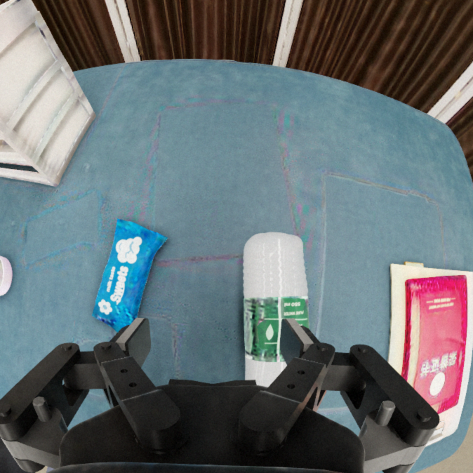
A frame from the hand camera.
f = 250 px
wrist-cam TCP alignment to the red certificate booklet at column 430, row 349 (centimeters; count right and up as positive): +30.3, -9.9
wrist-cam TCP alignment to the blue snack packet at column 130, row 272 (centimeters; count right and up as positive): -9.4, +1.4
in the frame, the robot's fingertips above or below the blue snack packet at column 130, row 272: below
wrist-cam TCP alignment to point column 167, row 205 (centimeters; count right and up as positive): -6.0, +8.9
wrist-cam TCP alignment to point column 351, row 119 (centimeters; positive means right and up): +22.2, +24.7
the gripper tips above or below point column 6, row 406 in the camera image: above
